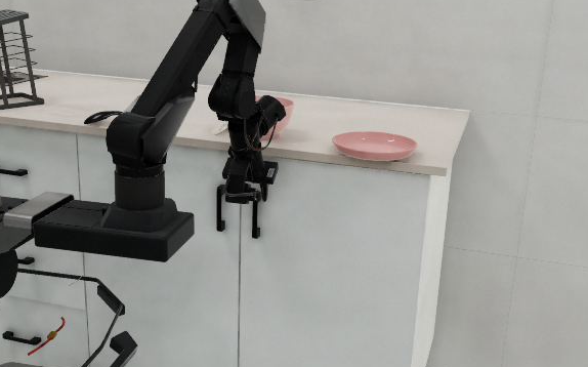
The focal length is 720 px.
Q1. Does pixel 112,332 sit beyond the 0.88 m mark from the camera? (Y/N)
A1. Y

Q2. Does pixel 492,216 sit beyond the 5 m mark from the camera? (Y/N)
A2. N

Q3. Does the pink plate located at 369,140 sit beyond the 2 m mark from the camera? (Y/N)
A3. N

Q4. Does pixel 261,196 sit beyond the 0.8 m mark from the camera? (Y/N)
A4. Y

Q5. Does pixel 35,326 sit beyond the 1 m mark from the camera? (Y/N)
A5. Y

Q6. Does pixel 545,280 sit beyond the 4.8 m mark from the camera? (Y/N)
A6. N

